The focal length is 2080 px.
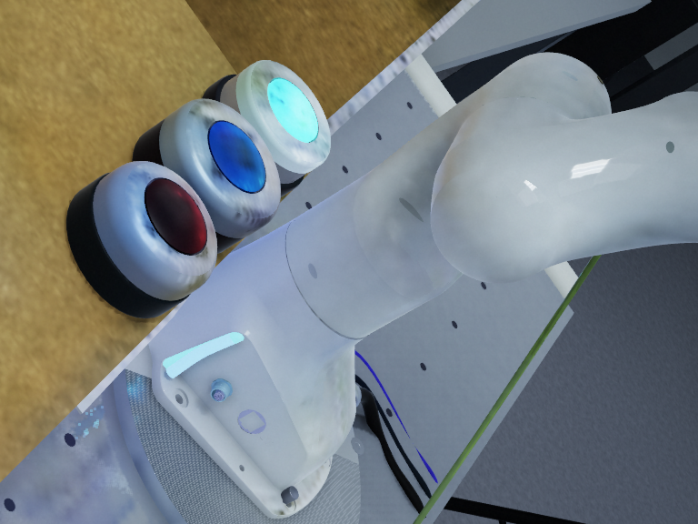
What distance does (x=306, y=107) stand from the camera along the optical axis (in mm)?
1114

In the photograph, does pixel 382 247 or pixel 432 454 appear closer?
pixel 382 247

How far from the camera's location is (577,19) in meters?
2.695

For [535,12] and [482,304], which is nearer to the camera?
[482,304]

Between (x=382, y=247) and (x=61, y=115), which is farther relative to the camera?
(x=382, y=247)

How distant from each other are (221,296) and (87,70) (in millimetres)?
613

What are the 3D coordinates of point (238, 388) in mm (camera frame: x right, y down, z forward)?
(-87, 100, 1647)

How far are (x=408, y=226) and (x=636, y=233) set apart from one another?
0.599 feet

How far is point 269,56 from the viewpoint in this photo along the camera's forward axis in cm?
163.6

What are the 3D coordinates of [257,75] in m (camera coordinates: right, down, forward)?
(-0.048, -0.098, 1.096)

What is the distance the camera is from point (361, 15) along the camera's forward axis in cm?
178.6

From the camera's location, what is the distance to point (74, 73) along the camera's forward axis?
1.032 metres

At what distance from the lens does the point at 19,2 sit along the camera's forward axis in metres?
1.023

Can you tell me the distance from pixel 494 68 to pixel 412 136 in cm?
81.9

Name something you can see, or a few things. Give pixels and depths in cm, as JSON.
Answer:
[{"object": "red button lens", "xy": [166, 219], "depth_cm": 96.2}, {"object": "blue button lens", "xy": [239, 170], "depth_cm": 102.8}, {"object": "turquoise button lens", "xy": [299, 116], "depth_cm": 110.3}]

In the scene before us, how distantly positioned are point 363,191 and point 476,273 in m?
0.148

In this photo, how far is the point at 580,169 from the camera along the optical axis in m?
1.462

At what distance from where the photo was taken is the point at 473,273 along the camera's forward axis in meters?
1.480
